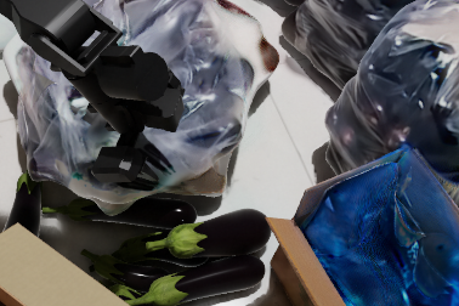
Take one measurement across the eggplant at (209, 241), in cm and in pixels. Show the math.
Real size ≈ 6.3 cm
Edge pixels: (204, 221), (213, 256)
Size in pixels = √((213 - 204)² + (256 - 221)²) = 36 px
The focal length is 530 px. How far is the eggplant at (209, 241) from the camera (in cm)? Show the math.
Depth = focal length · real size / size in pixels = 530 · 6.3 / 36 = 92.8 cm
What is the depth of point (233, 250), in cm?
94.4
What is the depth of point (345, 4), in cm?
107.8
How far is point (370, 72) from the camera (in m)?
0.911
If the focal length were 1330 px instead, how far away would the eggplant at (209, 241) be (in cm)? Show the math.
Depth = focal length · real size / size in pixels = 1330 · 6.3 / 36 = 232.8 cm
